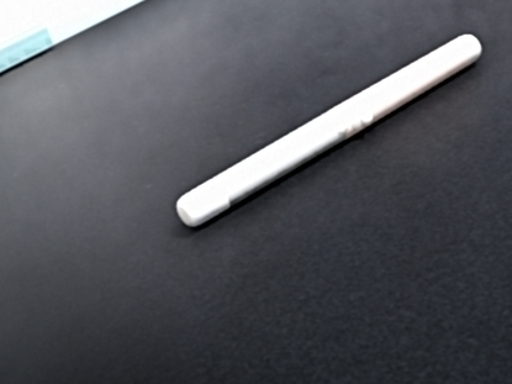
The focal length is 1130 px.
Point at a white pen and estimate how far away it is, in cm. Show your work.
Position in the image: (217, 196)
Opposite edges: (180, 217), (342, 122)
Size in the image = √((342 − 180)² + (217 − 122)²) = 188 px
True size ≈ 6.8 cm
Depth = focal length × true size / size in the image = 1130 × 6.8 / 188 = 40.9 cm
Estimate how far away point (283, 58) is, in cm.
49.6
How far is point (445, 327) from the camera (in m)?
0.31
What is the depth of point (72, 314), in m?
0.35
